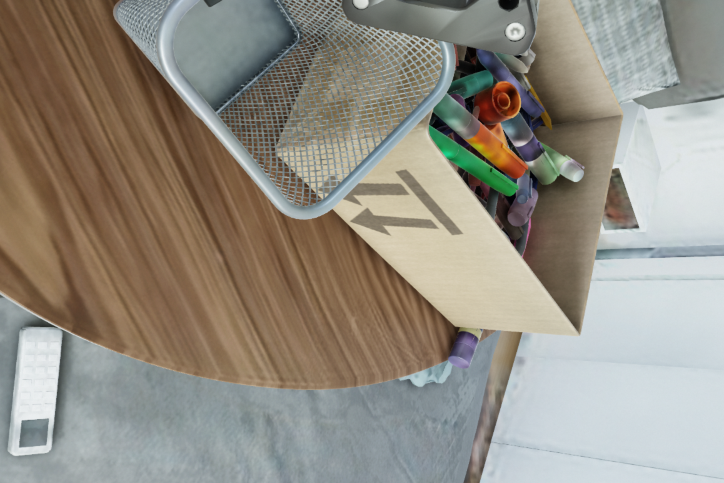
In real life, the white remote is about 14.2 centimeters long.
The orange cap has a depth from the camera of 46.6 centimeters.
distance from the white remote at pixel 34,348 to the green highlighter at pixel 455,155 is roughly 56.4 centimeters
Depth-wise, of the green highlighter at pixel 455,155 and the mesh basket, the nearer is the mesh basket.
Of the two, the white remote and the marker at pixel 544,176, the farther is the white remote.
